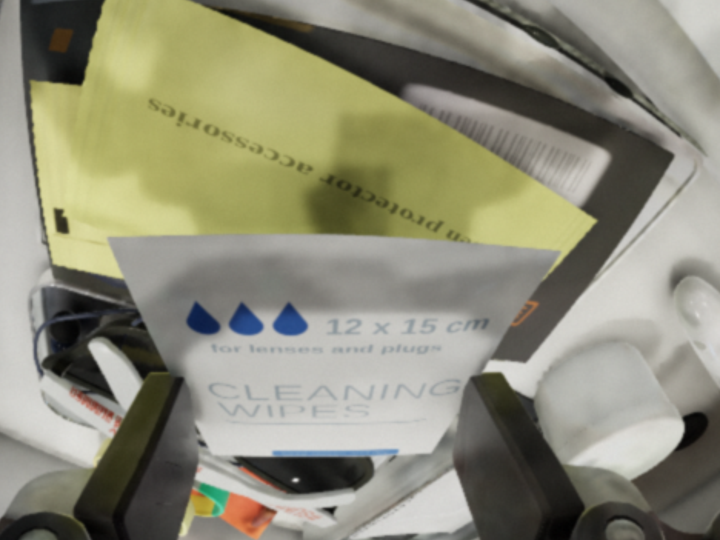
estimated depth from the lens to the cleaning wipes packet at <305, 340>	69 mm
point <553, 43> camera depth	94 mm
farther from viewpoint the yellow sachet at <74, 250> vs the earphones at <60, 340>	the earphones
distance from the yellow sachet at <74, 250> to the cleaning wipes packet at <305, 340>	84 mm
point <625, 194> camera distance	117 mm
